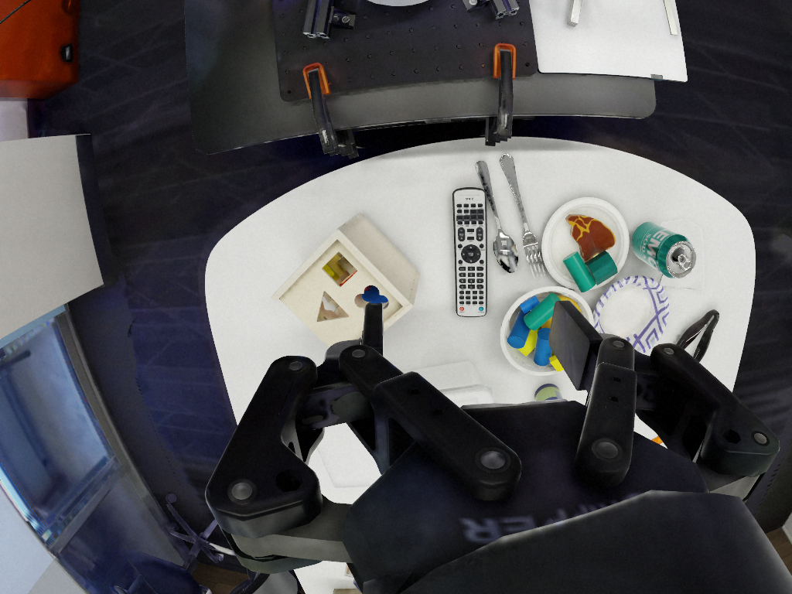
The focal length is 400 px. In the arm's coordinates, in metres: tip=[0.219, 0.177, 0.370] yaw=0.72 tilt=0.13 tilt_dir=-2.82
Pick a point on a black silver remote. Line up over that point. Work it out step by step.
Black silver remote: at (469, 223)
Going straight down, the gripper lands at: (452, 196)
Error right in the image ≈ 0.028 m
Error up in the image ≈ -0.036 m
Image right, in the arm's axes = (cos(yaw), sin(yaw)) = (cos(0.72), sin(0.72)) = (0.752, 0.659)
Image up, in the arm's axes = (-sin(yaw), cos(yaw)) = (-0.659, 0.752)
Move = error right × image right + error up × image up = 0.028 × (0.752, 0.659) + (-0.036) × (-0.659, 0.752) = (0.045, -0.009) m
New position = tip + move = (0.219, 0.177) + (0.045, -0.009) = (0.264, 0.168) m
Length of the move = √(0.045² + (-0.009)²) = 0.046 m
Lined up already (within 0.02 m)? 0.046 ≥ 0.02, so no
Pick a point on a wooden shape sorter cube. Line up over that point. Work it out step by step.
Wooden shape sorter cube: at (346, 240)
Going straight down, the gripper lands at: (452, 196)
Error right in the image ≈ -0.132 m
Error up in the image ≈ -0.041 m
Image right, in the arm's axes = (cos(yaw), sin(yaw)) = (cos(0.72), sin(0.72)) = (0.752, 0.659)
Image up, in the arm's axes = (-sin(yaw), cos(yaw)) = (-0.659, 0.752)
Move = error right × image right + error up × image up = -0.132 × (0.752, 0.659) + (-0.041) × (-0.659, 0.752) = (-0.072, -0.118) m
New position = tip + move = (0.219, 0.177) + (-0.072, -0.118) = (0.147, 0.059) m
Length of the move = √((-0.072)² + (-0.118)²) = 0.138 m
Lined up already (within 0.02 m)? 0.138 ≥ 0.02, so no
